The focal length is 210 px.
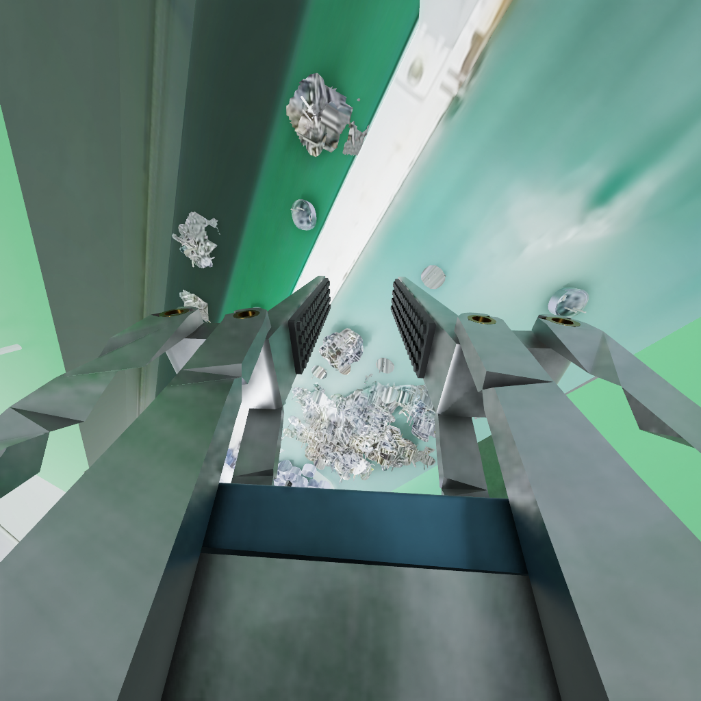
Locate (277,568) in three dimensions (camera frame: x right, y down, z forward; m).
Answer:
(-0.005, 0.016, 0.015)

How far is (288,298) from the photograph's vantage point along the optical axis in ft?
0.262

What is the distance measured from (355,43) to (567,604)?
0.304 meters

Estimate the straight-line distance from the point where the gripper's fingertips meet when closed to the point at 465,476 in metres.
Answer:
0.107

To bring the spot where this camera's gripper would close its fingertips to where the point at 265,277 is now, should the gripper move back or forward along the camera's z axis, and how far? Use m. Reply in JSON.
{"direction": "forward", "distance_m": 0.146}

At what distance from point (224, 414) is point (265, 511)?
0.011m

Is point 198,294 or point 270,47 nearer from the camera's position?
point 270,47

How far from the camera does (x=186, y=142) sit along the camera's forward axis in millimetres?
227

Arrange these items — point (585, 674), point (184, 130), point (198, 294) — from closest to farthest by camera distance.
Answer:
point (585, 674), point (184, 130), point (198, 294)

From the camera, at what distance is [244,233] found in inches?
10.06

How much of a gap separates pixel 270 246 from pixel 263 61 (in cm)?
14.9

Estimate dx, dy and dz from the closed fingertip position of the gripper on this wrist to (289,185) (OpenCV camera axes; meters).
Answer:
(-0.072, -0.142, 0.092)

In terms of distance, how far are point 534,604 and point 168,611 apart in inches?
0.92

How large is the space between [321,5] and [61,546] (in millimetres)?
321

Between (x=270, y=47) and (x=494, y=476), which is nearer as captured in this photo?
(x=270, y=47)

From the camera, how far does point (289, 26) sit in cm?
17.1

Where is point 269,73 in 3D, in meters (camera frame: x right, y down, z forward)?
(-0.073, -0.251, 0.186)

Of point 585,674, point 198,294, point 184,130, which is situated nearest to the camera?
point 585,674

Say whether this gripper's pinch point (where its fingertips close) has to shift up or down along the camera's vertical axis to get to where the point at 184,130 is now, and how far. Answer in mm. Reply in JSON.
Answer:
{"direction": "up", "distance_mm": 203}

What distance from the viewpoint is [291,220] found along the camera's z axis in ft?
0.774

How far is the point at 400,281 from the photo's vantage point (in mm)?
115

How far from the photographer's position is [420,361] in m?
0.068

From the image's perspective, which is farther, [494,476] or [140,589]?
[494,476]

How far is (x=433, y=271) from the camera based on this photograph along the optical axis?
8.69 inches

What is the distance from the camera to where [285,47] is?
17.7 centimetres

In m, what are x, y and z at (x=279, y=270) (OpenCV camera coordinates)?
(-0.091, -0.104, 0.265)

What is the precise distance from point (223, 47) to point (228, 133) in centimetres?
5.7
